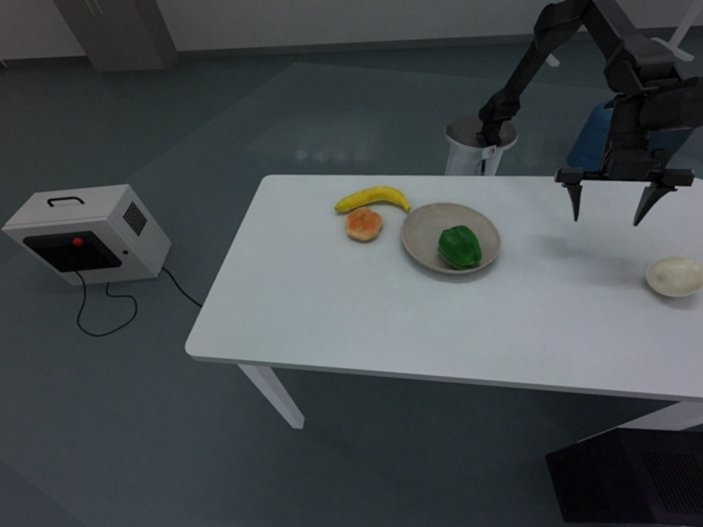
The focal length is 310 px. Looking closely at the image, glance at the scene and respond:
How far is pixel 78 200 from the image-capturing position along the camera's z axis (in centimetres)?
139.0

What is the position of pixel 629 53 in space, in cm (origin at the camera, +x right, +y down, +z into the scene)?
(44.1, -33.3, 48.7)

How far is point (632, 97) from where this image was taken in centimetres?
51.1

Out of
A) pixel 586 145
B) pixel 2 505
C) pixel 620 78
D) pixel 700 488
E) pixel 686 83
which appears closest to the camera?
pixel 686 83

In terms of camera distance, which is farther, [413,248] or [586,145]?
[586,145]

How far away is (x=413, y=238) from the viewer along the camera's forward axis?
722 millimetres

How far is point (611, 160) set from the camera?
511 millimetres

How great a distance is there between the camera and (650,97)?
47.5 cm

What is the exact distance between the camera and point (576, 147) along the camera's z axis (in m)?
2.042

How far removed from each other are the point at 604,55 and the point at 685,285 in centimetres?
43.1

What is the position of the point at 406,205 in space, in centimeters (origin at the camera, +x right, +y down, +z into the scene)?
(13.8, -14.7, 77.6)

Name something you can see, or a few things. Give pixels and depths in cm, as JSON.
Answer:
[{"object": "yellow banana", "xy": [356, 198], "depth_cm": 78.7}, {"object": "pale yellow pear", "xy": [660, 272], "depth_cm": 56.8}, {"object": "green pepper", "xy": [457, 253], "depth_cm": 61.8}]

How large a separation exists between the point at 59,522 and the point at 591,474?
165.1cm

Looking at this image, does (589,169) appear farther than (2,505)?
Yes

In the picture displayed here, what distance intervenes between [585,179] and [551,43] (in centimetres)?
34.7

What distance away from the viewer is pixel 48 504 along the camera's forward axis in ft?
3.467

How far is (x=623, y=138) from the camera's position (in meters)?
0.520

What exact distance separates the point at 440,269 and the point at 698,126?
0.421 m
